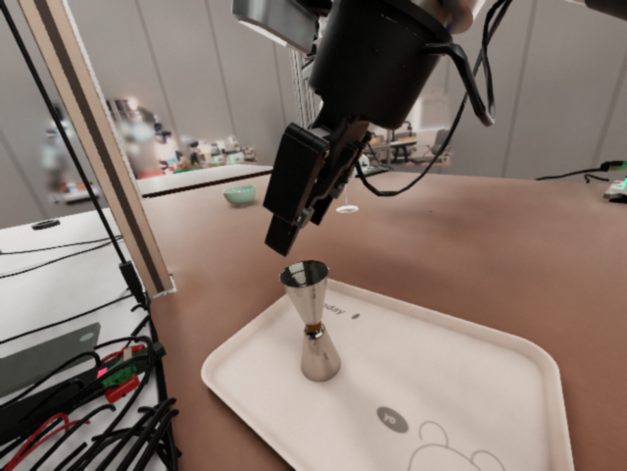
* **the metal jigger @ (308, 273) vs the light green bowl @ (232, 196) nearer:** The metal jigger
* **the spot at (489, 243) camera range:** 486 millimetres
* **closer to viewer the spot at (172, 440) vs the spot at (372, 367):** The spot at (172, 440)
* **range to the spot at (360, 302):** 359 millimetres
